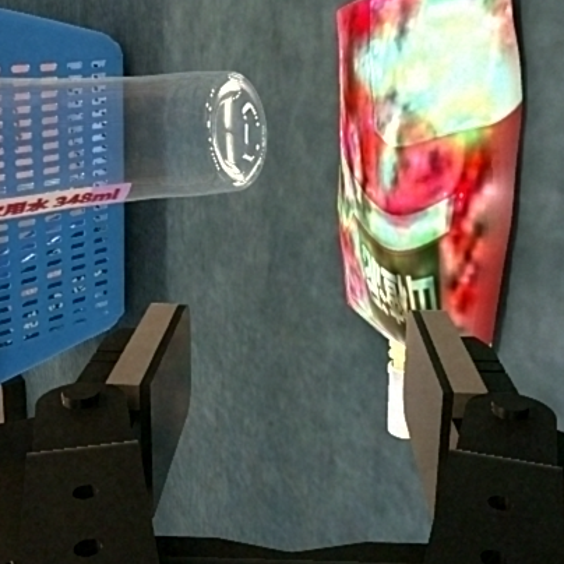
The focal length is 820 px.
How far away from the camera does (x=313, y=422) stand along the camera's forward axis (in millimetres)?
392

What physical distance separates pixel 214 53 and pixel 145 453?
321mm

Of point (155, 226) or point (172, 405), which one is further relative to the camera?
point (155, 226)

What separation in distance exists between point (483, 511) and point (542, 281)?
19.5 centimetres

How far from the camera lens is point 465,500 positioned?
0.274 ft

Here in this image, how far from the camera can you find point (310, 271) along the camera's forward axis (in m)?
0.373

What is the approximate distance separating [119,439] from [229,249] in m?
0.330

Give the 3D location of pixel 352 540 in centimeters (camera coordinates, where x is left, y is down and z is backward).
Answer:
(-3.2, 11.7, -38.1)

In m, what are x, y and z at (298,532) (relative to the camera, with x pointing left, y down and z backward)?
(-0.008, 0.125, -0.420)

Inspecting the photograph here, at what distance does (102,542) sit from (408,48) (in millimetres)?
237

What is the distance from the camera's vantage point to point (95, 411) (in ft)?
0.363

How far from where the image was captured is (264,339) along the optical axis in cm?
41.7

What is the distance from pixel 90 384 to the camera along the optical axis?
0.115 meters

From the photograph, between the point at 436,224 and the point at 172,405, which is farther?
the point at 436,224

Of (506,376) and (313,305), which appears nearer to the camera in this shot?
(506,376)

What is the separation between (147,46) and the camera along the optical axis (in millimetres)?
473

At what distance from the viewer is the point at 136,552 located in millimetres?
75
